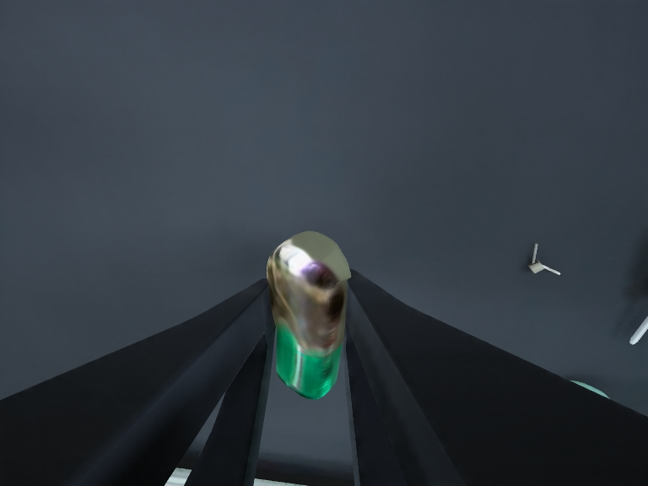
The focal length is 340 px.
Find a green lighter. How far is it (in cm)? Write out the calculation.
Pixel: (305, 359)
Edges: (308, 231), (308, 399)
Span in pixels = 399 − 231 = 168 px
Real span ≈ 4.2 cm
Depth = focal length × real span ÷ span in pixels = 340 × 4.2 ÷ 168 = 8.5 cm
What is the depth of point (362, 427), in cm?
6.3
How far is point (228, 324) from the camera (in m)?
0.050
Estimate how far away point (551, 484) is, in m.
0.017
